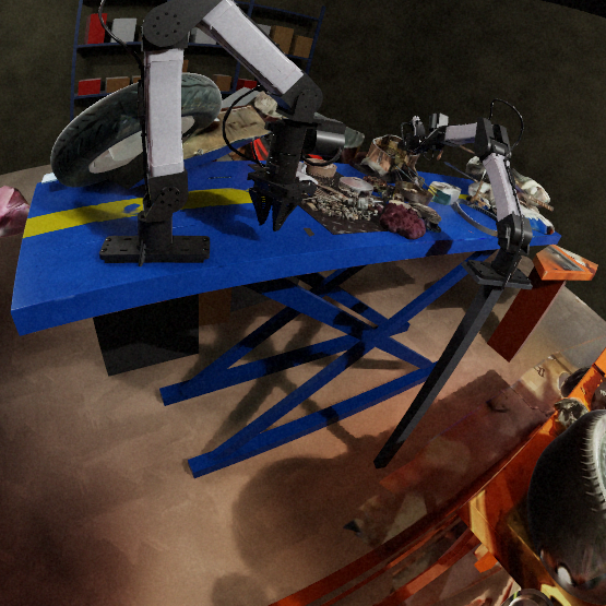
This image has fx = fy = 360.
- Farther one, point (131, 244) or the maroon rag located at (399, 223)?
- the maroon rag located at (399, 223)
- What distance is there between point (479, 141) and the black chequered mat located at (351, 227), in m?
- 0.452 meters
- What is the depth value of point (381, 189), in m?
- 1.168 meters
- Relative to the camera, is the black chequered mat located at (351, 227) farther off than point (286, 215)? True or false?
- true
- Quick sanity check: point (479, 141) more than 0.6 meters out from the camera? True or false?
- true
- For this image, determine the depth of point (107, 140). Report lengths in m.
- 0.579 meters
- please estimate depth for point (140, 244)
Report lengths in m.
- 0.580 meters
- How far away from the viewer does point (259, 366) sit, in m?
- 1.679 meters
